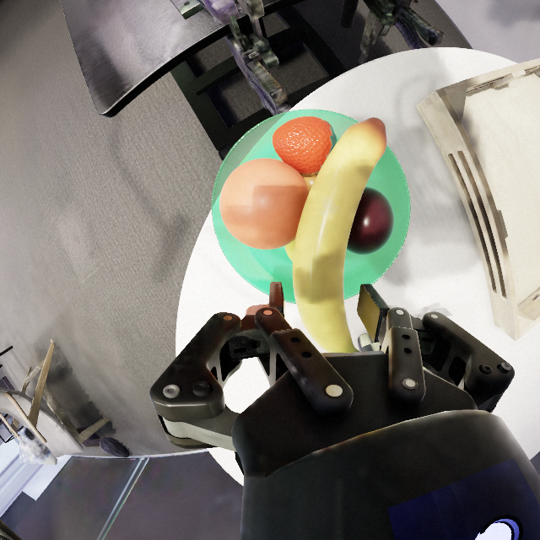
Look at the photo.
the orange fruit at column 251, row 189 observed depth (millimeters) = 167
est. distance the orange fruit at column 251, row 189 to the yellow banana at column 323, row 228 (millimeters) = 53
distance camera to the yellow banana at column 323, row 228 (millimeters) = 160
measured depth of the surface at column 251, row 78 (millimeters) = 274
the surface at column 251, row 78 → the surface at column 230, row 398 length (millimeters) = 433
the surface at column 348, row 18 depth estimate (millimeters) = 290
